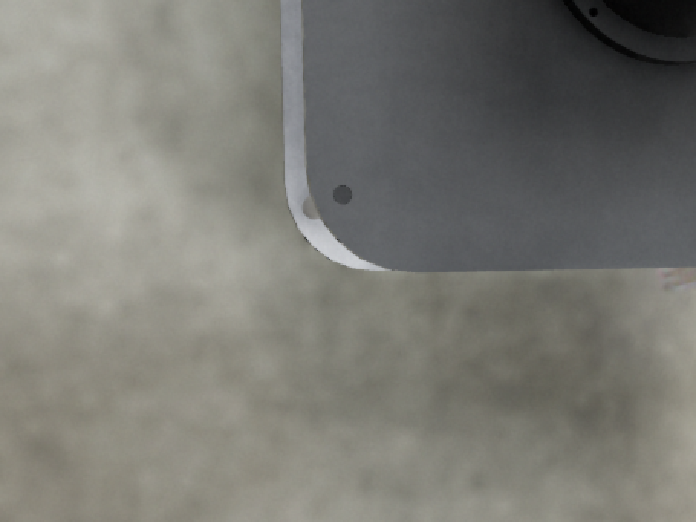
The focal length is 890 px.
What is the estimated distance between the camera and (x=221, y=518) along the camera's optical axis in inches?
38.66

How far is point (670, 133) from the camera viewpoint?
643 mm

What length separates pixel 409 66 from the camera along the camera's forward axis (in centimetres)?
61.0

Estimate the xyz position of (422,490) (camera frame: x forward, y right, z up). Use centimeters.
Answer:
(102.1, 8.7, -26.7)

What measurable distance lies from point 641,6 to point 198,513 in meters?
0.691

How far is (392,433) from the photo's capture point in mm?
1014

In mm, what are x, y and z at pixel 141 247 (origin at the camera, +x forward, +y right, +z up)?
(969, -220, 14)

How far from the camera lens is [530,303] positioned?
1.043 m

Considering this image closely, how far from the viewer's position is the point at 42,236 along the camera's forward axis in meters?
0.952

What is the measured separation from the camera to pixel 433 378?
102.3cm

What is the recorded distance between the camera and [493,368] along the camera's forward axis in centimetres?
103.5

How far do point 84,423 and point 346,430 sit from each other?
0.282 meters

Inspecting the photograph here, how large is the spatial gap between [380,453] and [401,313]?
16.3 centimetres

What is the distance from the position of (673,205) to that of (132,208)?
56.9 centimetres

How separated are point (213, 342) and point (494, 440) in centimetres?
34.7

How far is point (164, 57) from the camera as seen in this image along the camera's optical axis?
38.32 inches

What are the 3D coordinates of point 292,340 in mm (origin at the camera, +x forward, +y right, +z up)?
(996, -61, -89)

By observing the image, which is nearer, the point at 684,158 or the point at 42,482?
the point at 684,158

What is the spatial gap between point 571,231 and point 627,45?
0.137 metres
